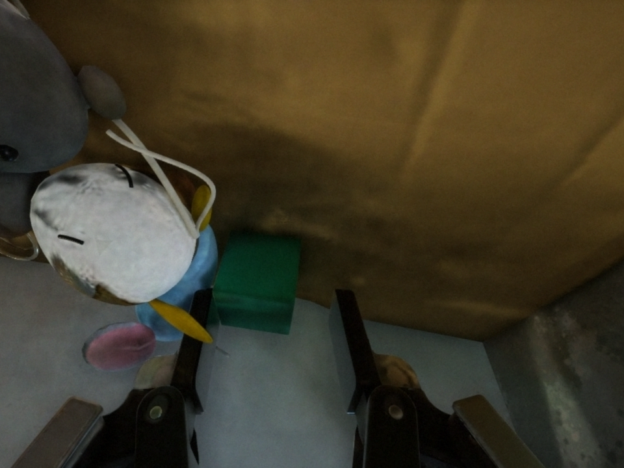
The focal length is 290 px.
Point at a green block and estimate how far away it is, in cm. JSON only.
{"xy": [254, 260], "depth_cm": 11.1}
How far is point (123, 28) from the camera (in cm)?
6.8
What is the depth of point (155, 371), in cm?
8.9
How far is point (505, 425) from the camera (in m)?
0.069
